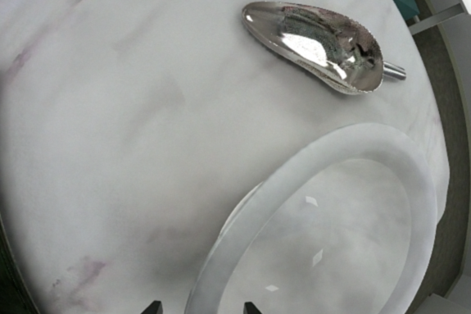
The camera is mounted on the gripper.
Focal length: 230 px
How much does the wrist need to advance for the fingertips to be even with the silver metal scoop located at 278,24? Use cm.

Approximately 15.4 cm.

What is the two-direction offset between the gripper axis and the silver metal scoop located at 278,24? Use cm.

The alignment correction needed for the silver metal scoop located at 278,24 in the gripper frame is 8.4 cm to the right and 22.0 cm up.

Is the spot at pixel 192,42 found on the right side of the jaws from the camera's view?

no

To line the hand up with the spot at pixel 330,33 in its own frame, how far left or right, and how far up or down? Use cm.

Aligning the claw with the spot at pixel 330,33 in the gripper's frame takes 15.9 cm to the right and 22.1 cm up.

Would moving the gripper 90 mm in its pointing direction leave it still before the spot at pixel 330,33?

yes

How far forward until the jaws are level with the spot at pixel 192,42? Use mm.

About 134 mm.

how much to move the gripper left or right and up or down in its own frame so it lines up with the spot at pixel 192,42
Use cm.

Aligning the claw with the spot at pixel 192,42 in the tool frame takes 1.4 cm to the left and 18.5 cm up.

